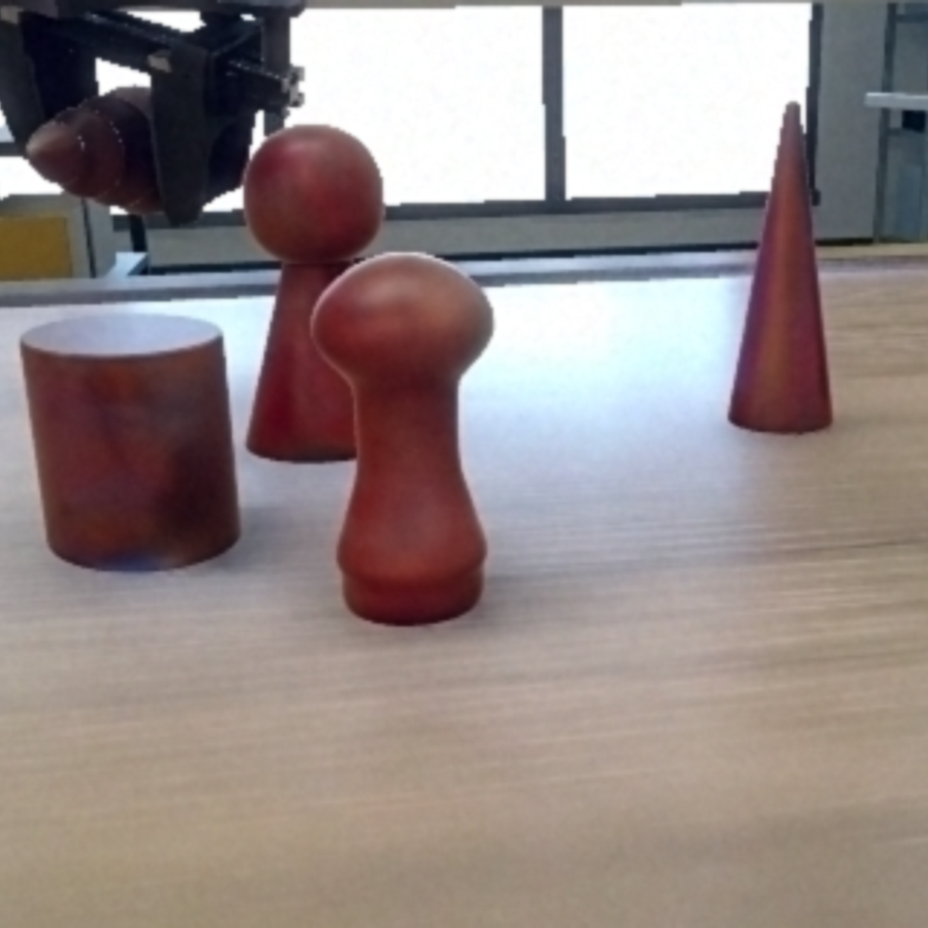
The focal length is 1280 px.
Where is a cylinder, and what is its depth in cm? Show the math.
Pixel: (158, 468)
Endpoints: (35, 451), (231, 433)
Size in the image = √((231 - 35)² + (451 - 433)²) = 197 px
Physical size ≈ 3.5 cm
Depth = focal length · physical size / size in the image = 1280 · 3.5 / 197 = 22.7 cm
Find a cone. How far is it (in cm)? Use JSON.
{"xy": [781, 346], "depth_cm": 29.9}
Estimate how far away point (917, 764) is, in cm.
16.2
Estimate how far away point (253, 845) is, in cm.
14.7
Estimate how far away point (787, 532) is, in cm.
24.1
